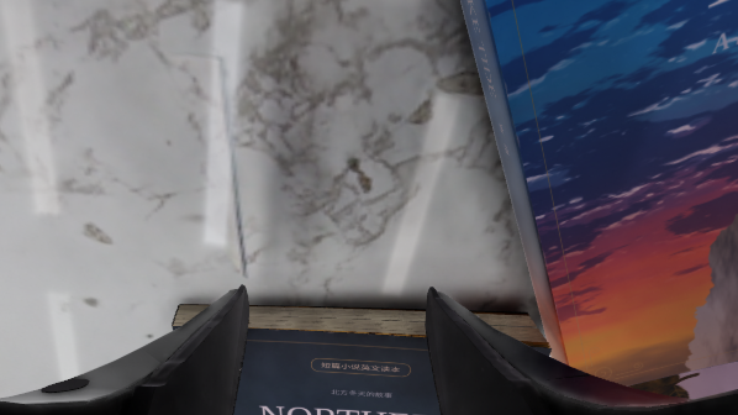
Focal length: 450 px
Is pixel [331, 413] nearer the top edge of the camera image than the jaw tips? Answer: no
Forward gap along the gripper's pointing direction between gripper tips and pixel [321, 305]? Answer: 1.9 centimetres
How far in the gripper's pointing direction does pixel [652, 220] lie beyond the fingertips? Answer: 1.3 centimetres
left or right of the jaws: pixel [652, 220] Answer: right
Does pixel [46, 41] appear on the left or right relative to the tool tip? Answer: left
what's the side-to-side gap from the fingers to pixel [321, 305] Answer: left: 0.7 centimetres
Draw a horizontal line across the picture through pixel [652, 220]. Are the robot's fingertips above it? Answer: no
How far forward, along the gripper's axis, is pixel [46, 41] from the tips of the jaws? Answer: 5.4 centimetres
